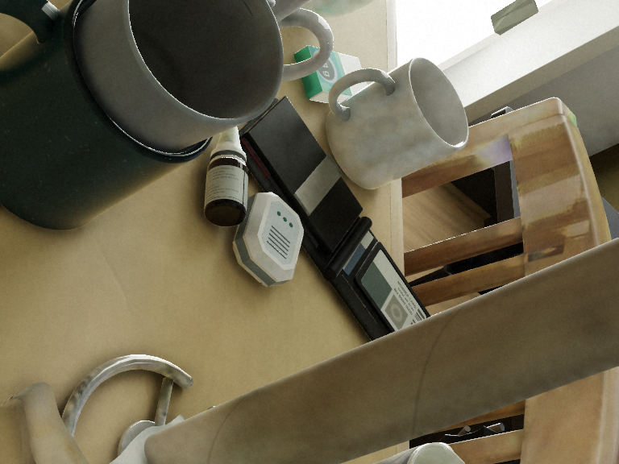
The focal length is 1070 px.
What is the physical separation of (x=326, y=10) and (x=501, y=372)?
468 millimetres

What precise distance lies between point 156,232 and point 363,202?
0.764 ft

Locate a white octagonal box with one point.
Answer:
(257, 242)

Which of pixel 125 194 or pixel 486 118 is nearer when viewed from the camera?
pixel 125 194

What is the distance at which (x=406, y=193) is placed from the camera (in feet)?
3.40

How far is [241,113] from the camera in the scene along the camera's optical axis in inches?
20.09

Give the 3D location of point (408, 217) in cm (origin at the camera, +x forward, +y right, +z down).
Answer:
(247.9, 22.9, -3.3)

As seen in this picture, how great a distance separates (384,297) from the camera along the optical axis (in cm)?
77.5

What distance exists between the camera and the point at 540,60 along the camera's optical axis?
7.823ft

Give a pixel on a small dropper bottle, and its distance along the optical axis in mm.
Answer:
[227, 205], 652 mm

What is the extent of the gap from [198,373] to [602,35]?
1887mm

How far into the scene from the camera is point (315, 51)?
822 mm

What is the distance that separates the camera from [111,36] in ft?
1.55

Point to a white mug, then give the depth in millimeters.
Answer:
(402, 123), 773 millimeters

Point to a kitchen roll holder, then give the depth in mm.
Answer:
[75, 397], 527 mm

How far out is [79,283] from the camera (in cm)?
56.7

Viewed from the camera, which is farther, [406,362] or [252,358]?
[252,358]

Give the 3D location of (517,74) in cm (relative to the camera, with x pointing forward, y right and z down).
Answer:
(241.5, 47.1, -35.6)

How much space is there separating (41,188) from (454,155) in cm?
53.0

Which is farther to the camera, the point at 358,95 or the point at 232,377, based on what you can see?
the point at 358,95

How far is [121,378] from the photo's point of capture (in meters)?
0.56
